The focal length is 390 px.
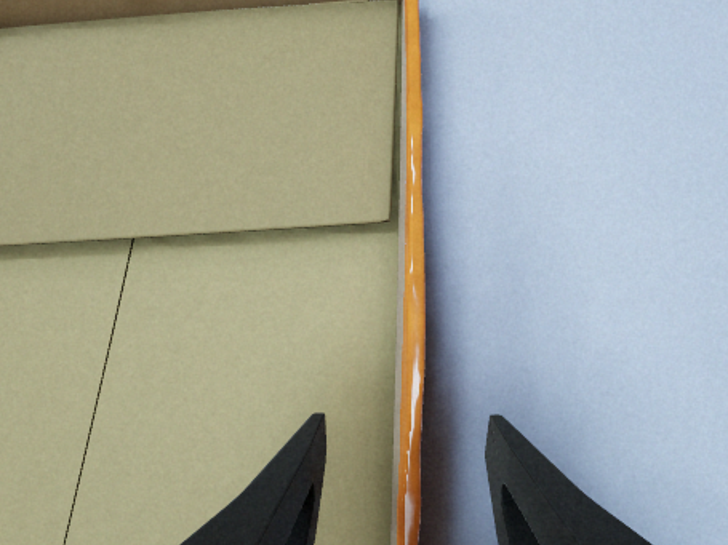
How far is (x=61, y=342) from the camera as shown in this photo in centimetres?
18.6

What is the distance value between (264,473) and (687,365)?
13.9 centimetres

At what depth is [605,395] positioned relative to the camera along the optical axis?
0.131 m

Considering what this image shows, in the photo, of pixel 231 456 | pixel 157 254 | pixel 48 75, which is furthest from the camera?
pixel 48 75

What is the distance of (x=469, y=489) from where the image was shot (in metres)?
0.138

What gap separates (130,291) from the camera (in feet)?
0.601

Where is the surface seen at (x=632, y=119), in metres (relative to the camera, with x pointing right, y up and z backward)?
(0.112, 0.064, -0.143)

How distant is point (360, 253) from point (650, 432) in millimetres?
120

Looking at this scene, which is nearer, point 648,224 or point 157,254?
point 648,224

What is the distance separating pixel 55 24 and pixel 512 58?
0.241 metres

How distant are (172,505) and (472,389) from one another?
118 mm

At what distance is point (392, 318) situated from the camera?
15.1 centimetres

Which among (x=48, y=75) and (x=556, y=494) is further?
(x=48, y=75)

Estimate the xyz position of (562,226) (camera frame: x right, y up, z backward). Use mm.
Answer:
(79, 19, -144)

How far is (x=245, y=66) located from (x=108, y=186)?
82 mm

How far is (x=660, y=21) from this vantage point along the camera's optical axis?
147 millimetres

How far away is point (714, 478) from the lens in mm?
119

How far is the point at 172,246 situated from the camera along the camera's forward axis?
0.182 meters

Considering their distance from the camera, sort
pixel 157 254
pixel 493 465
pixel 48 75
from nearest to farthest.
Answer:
1. pixel 493 465
2. pixel 157 254
3. pixel 48 75

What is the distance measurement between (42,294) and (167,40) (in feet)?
0.438

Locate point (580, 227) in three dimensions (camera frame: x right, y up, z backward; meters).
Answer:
(0.085, 0.018, -0.142)

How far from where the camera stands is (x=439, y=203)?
0.518 ft

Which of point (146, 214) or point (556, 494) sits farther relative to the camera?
point (146, 214)
